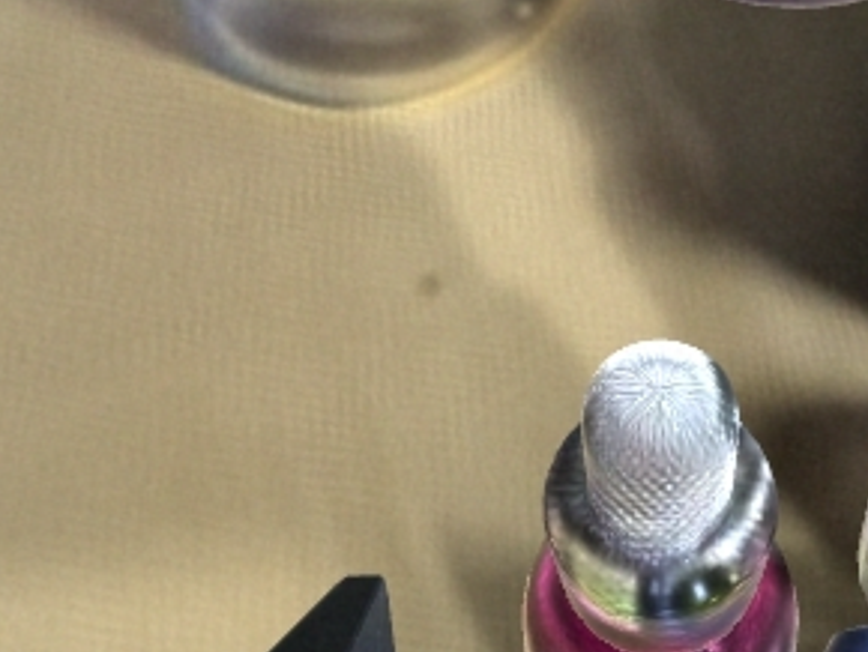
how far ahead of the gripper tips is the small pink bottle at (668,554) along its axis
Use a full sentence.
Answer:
The forward offset of the small pink bottle at (668,554) from the gripper's fingertips along the gripper's axis is 1.1 in.
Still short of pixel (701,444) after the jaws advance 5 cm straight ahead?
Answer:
No
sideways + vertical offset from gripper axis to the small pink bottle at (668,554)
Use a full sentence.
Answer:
To line the gripper up with the small pink bottle at (668,554) in its own frame, it should move 0.1 in right and 0.6 in down.
